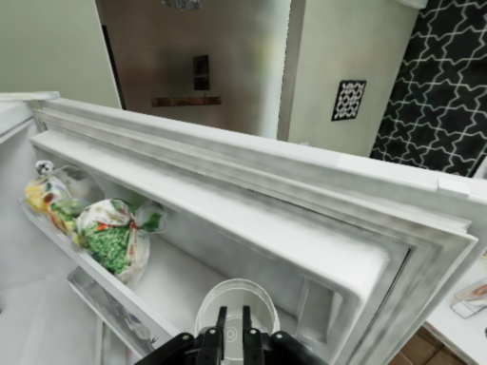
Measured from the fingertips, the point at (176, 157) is 18.3 centimetres away.
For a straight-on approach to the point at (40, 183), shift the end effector 36.6 centimetres to the left and 14.1 centimetres up.
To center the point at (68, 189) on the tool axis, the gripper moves 34.7 centimetres to the left and 13.3 centimetres up.
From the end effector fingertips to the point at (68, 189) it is 42.8 centimetres.
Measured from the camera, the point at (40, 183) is 37.3 centimetres away.
